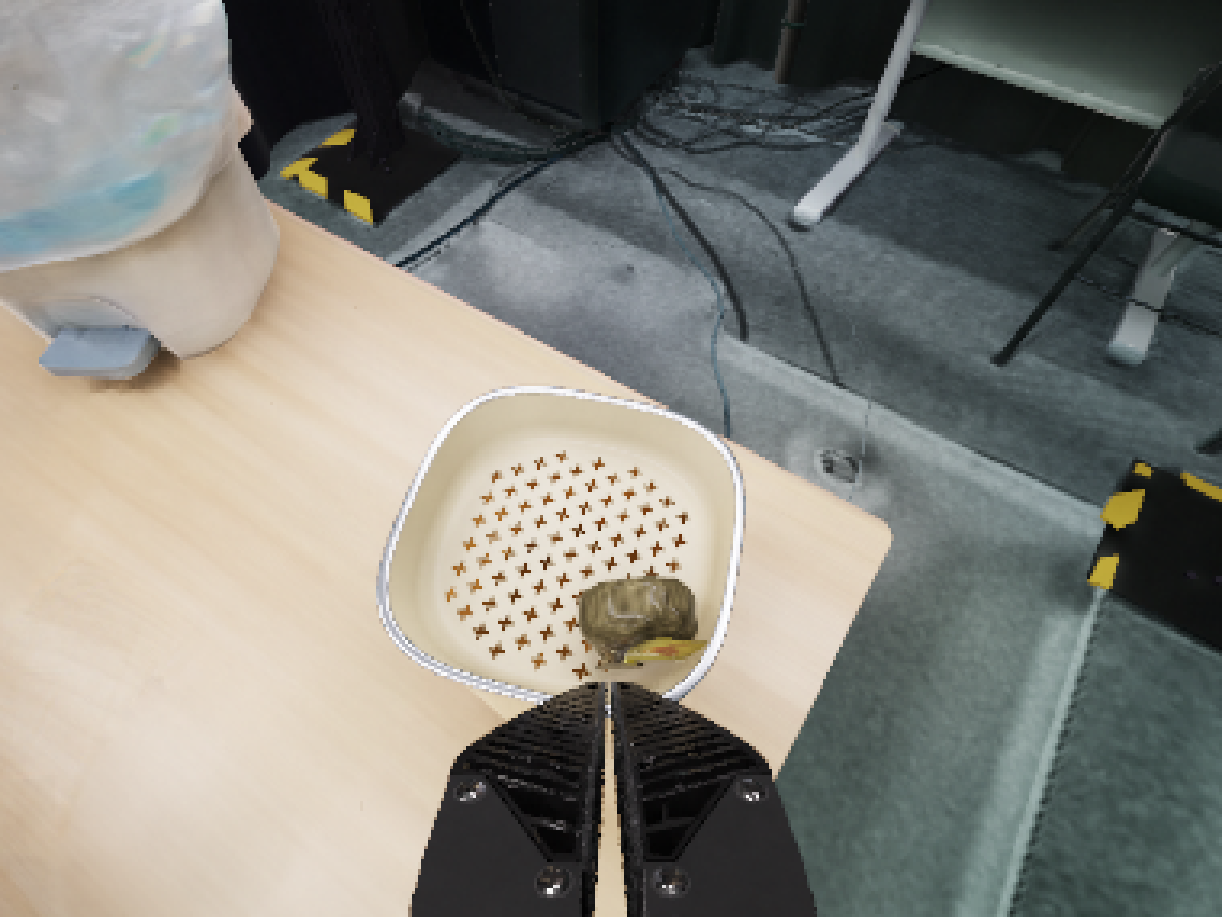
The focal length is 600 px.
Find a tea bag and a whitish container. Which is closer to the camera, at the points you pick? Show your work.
Tea bag: at (635, 609), depth ~ 21.9 cm
Whitish container: at (75, 37), depth ~ 29.8 cm
Compare the depths: 21.9 < 29.8
Closer: tea bag
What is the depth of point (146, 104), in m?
0.33
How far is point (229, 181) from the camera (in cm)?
43.9
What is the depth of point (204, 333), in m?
0.45
